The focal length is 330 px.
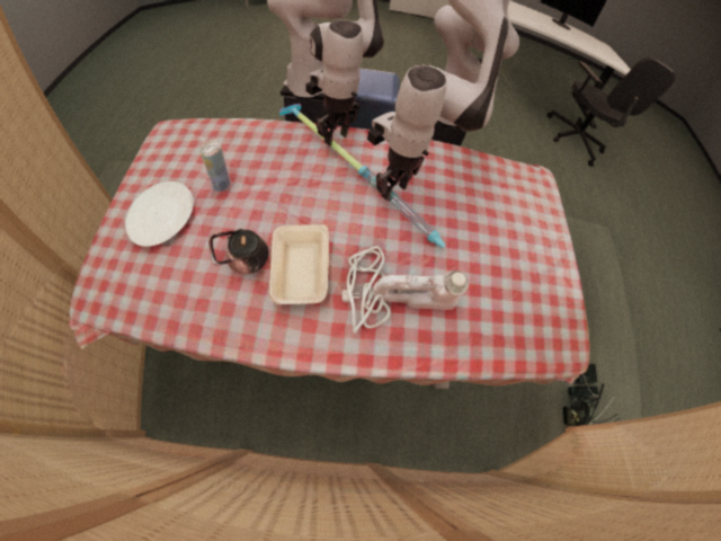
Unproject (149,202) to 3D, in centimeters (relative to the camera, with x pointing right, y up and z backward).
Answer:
(-57.9, 18.7, -76.5)

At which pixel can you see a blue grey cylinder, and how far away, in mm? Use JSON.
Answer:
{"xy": [213, 169], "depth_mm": 724}

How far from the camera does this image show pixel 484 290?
761 millimetres

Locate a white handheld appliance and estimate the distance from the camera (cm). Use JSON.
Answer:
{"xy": [441, 293], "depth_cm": 65.5}

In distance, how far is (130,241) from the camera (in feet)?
2.36

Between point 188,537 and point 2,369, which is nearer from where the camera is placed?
point 188,537

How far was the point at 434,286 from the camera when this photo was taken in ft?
2.13

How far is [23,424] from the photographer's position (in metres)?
0.46

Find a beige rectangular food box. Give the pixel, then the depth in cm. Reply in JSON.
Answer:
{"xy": [309, 251], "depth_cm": 75.2}

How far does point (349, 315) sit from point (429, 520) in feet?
1.45

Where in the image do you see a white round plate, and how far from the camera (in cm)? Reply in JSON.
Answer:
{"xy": [157, 207], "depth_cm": 76.3}

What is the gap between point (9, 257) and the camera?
1.642 ft

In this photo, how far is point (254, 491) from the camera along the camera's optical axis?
1.860 ft

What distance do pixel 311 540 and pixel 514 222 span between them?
0.89 metres

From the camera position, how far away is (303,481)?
742 mm

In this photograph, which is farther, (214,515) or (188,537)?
(214,515)

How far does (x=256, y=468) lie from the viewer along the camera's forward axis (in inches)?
32.56

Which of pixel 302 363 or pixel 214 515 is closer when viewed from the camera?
pixel 214 515

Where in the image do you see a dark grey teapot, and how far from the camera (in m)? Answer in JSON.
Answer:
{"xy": [250, 260], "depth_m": 0.675}

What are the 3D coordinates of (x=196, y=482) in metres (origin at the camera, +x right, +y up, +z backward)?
(-0.344, -0.446, -0.533)

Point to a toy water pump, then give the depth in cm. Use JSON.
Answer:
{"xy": [410, 215], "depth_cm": 79.8}

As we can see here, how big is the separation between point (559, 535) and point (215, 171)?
1002mm

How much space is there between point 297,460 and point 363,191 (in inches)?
39.16
